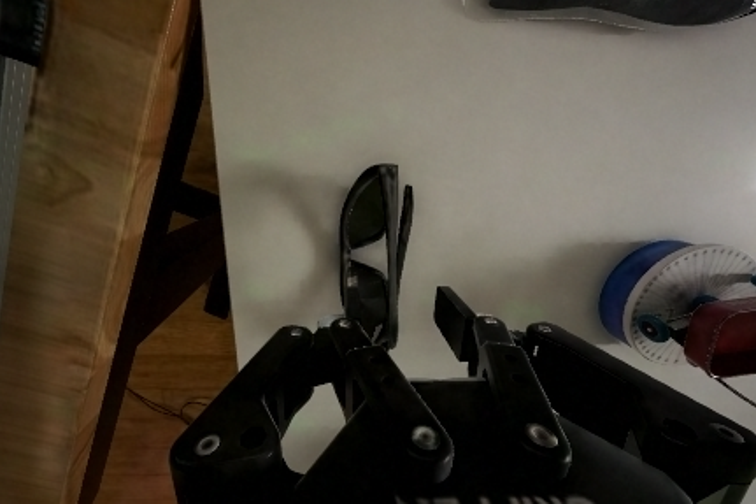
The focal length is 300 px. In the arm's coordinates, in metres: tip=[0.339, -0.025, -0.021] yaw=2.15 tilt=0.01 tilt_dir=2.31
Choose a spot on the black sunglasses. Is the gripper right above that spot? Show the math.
Black sunglasses: pixel (379, 324)
Going straight down, the gripper lands at: (389, 286)
Error right in the picture ≈ 0.001 m
Error up in the picture ≈ -0.048 m
Picture right, in the arm's axes = (cos(yaw), sin(yaw)) = (cos(2.15), sin(2.15)) = (-0.547, 0.837)
Picture up, in the arm's axes = (-sin(yaw), cos(yaw)) = (-0.837, -0.547)
Move = error right × picture right + error up × picture up = 0.001 × (-0.547, 0.837) + (-0.048) × (-0.837, -0.547) = (0.040, 0.027) m
New position = tip + move = (0.339, -0.025) + (0.040, 0.027) = (0.379, 0.002) m
Distance to move = √(0.040² + 0.027²) = 0.048 m
Lined up (within 0.02 m)? 0.048 ≥ 0.02, so no
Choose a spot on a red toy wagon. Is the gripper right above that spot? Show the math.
Red toy wagon: pixel (751, 331)
Going straight down, the gripper lands at: (389, 286)
Error right in the picture ≈ 0.254 m
Error up in the picture ≈ -0.034 m
Picture right, in the arm's axes = (cos(yaw), sin(yaw)) = (cos(2.15), sin(2.15)) = (-0.547, 0.837)
Picture up, in the arm's axes = (-sin(yaw), cos(yaw)) = (-0.837, -0.547)
Move = error right × picture right + error up × picture up = 0.254 × (-0.547, 0.837) + (-0.034) × (-0.837, -0.547) = (-0.110, 0.231) m
New position = tip + move = (0.339, -0.025) + (-0.110, 0.231) = (0.229, 0.206) m
Distance to move = √((-0.110)² + 0.231²) = 0.256 m
Lined up (within 0.02 m)? 0.256 ≥ 0.02, so no
